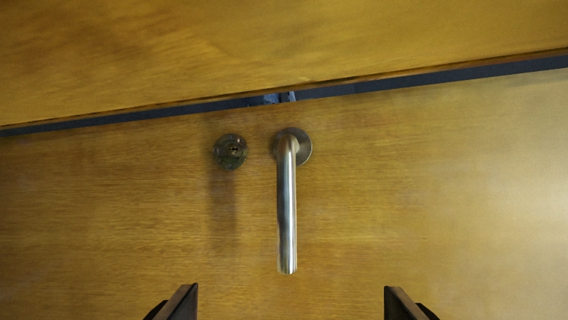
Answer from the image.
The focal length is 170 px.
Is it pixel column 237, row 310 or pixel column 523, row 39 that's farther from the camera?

pixel column 237, row 310

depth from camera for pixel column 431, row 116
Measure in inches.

7.5

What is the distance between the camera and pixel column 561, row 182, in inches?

6.5

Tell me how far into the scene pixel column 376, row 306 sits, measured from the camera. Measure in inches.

7.2

